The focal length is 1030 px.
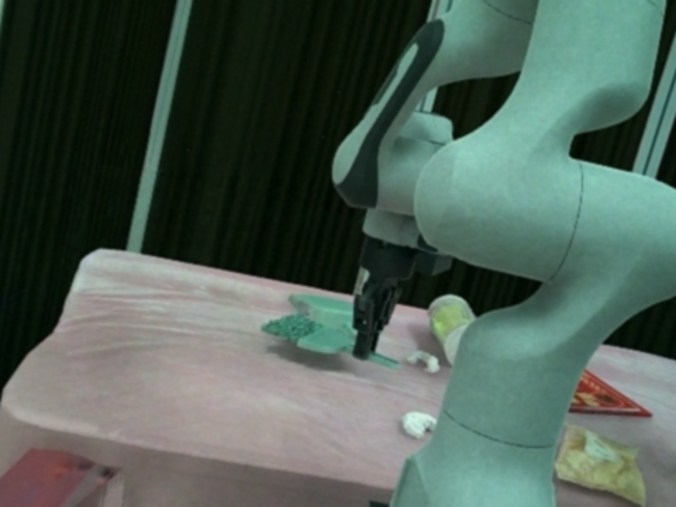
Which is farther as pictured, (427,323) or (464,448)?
(427,323)

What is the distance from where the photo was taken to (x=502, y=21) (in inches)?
44.86

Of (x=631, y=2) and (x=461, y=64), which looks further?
(x=461, y=64)

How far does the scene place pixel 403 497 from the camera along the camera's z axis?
0.974 metres

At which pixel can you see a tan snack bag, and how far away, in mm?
(617, 473), 1281 mm

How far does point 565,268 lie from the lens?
883mm

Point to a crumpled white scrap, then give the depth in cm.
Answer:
(409,421), 130.6 cm

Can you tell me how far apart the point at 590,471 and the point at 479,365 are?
0.446m

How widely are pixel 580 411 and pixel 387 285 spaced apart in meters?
0.366

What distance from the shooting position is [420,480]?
942 mm

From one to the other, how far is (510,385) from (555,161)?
0.195m

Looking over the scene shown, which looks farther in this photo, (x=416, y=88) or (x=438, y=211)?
(x=416, y=88)

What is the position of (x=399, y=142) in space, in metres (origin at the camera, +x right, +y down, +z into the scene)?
(0.076, -0.136, 1.280)

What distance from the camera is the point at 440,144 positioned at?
1.333 metres

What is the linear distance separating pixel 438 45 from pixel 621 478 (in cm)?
56.9

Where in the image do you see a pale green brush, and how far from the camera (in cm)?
(324, 334), 149.7 cm

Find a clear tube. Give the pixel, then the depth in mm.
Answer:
(438, 311), 1703 mm

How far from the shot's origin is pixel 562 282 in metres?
0.898

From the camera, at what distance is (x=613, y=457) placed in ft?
4.250

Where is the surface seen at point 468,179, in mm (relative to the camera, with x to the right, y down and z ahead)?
(108, -62, 866)

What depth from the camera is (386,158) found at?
4.121 feet
